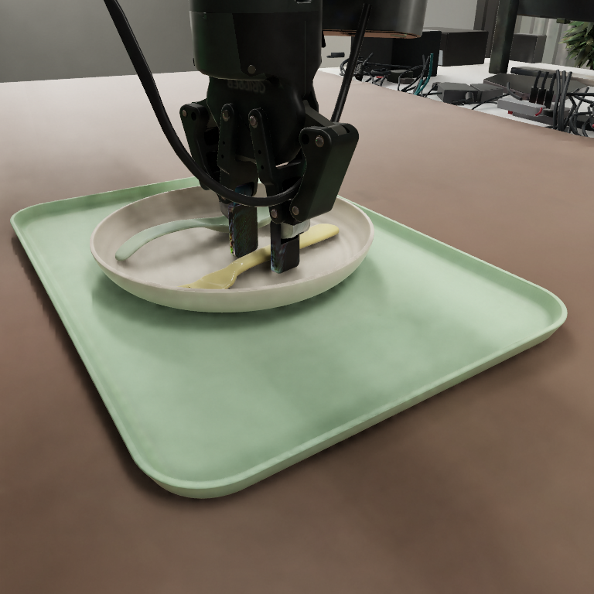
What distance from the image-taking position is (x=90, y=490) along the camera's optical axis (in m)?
0.226

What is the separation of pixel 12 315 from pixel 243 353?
15.9 centimetres

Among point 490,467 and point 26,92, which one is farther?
point 26,92

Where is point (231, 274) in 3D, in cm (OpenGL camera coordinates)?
(-4.3, 1.5, -35.7)

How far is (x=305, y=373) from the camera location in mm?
287

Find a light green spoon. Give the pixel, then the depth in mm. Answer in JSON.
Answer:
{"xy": [222, 225], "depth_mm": 416}

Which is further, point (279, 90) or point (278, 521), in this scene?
point (279, 90)

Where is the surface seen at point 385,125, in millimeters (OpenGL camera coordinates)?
(135, 262, -833)

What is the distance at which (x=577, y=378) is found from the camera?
0.952ft

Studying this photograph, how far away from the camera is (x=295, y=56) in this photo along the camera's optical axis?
296 millimetres

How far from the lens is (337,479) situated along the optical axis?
23.1cm

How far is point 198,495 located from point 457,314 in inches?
7.78

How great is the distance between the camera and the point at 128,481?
230 millimetres

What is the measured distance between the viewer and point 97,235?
14.97 inches

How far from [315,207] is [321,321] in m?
0.069

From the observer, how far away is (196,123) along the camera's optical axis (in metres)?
0.365

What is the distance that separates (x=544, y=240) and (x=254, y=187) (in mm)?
244

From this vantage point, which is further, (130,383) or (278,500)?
(130,383)
